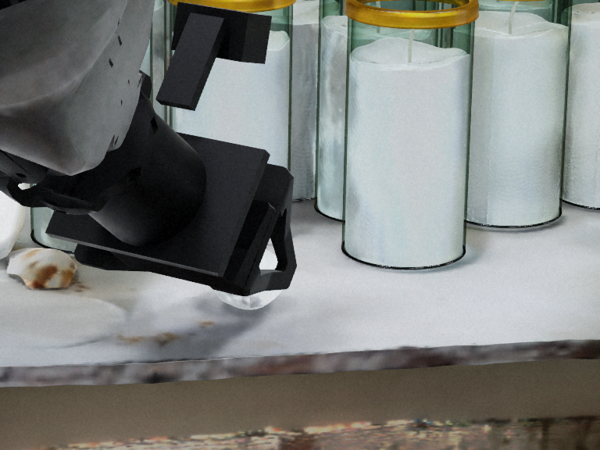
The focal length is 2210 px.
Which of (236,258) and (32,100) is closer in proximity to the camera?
(32,100)

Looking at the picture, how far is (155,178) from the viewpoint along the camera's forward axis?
102.5 centimetres

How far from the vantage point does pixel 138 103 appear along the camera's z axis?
1.018 metres

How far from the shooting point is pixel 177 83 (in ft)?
3.536

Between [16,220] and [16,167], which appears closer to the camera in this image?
[16,167]

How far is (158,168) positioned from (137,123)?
0.025 m

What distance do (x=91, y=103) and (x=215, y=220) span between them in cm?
22.8

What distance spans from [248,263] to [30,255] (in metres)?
0.185

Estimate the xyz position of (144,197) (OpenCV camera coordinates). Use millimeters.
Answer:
(-72, -13, 1028)

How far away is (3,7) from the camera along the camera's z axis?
916mm

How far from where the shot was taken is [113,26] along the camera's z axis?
75.5 centimetres

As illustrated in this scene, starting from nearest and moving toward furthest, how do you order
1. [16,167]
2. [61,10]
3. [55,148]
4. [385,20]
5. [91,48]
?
[61,10]
[91,48]
[55,148]
[16,167]
[385,20]

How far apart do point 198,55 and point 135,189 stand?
0.093 meters

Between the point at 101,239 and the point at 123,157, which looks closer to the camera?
the point at 123,157

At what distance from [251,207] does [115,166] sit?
0.304 ft

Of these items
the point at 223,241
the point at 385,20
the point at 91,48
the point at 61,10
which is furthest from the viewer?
the point at 385,20

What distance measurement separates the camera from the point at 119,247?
107.1 cm

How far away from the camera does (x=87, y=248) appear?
3.659 ft

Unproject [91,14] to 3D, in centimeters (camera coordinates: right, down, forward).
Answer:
(-6.5, -6.6, 69.6)

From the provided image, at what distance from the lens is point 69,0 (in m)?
0.671

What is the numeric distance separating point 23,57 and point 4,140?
155 mm

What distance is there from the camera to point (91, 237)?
1080 millimetres

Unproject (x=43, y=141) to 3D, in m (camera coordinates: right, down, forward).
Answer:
(-0.096, -0.031, 0.829)
